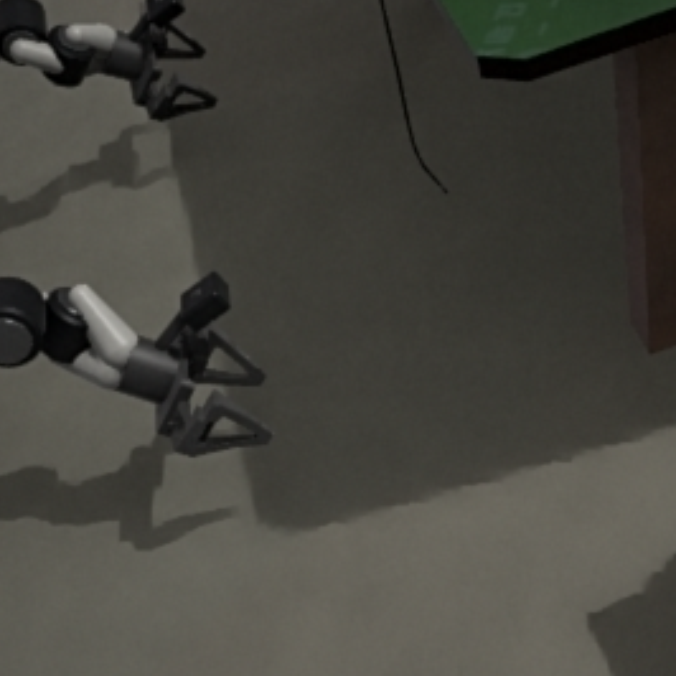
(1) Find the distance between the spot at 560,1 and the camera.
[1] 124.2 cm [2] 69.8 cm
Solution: 2
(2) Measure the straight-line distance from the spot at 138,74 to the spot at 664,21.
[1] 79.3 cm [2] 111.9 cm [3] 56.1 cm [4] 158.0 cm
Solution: 1
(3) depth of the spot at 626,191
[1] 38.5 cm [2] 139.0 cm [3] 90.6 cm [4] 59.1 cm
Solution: 3
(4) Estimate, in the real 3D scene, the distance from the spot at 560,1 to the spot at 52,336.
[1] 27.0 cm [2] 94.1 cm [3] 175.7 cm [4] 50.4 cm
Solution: 4
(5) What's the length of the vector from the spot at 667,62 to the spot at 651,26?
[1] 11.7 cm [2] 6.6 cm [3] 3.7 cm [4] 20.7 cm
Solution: 1
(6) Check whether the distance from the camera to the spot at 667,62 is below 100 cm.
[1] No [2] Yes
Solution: 2
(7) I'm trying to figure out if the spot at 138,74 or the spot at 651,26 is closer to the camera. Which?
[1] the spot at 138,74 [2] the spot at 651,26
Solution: 2
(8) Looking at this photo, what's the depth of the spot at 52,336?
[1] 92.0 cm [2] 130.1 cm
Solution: 1
